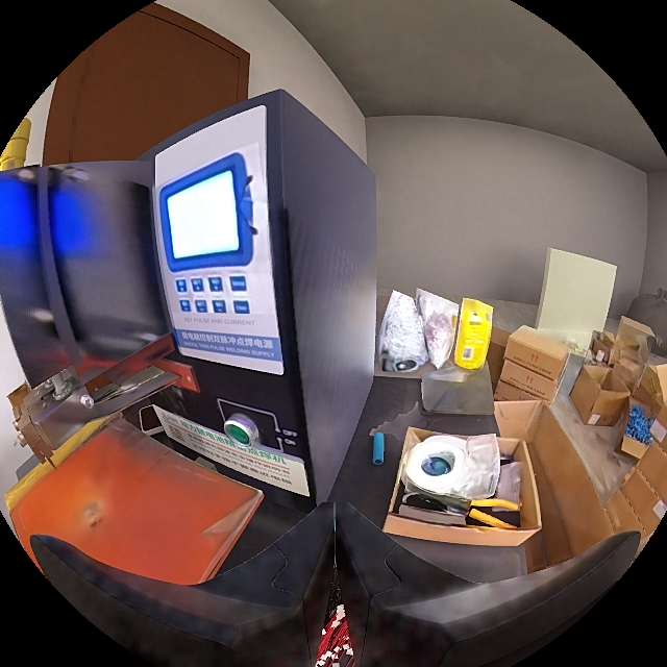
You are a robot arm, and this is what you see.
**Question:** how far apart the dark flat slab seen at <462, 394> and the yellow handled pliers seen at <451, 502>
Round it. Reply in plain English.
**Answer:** The real-world distance between the dark flat slab seen at <462, 394> and the yellow handled pliers seen at <451, 502> is approximately 25 centimetres.

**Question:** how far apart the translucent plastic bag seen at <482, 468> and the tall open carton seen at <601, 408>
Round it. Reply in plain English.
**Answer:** The real-world distance between the translucent plastic bag seen at <482, 468> and the tall open carton seen at <601, 408> is approximately 169 centimetres.

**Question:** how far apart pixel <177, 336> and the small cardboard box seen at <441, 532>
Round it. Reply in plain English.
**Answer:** The real-world distance between pixel <177, 336> and the small cardboard box seen at <441, 532> is approximately 30 centimetres.

